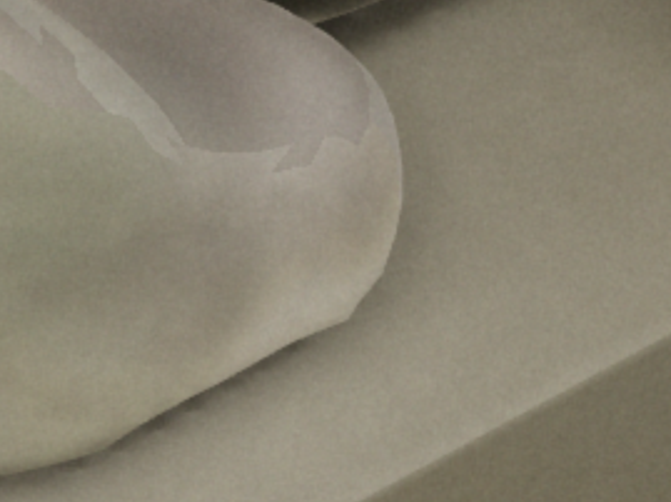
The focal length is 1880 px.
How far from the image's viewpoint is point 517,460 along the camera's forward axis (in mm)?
223

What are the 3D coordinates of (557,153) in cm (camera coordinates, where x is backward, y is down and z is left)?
(-23.5, -1.2, -2.7)

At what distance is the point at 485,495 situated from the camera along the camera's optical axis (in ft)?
0.742

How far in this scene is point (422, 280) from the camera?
0.223m

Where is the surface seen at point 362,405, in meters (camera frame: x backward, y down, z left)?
(-0.213, 0.018, -0.003)

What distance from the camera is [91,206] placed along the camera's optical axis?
169 mm

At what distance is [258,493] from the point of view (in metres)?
0.207

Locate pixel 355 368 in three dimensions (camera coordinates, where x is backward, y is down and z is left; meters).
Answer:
(-0.216, 0.013, -0.002)

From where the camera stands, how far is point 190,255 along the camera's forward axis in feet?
0.601

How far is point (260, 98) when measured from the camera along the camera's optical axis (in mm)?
185

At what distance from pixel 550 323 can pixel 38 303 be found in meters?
0.069

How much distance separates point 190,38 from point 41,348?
0.034 meters

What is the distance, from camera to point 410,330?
0.219 meters

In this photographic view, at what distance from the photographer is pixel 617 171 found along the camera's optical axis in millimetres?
234

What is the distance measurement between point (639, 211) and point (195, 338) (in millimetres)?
63
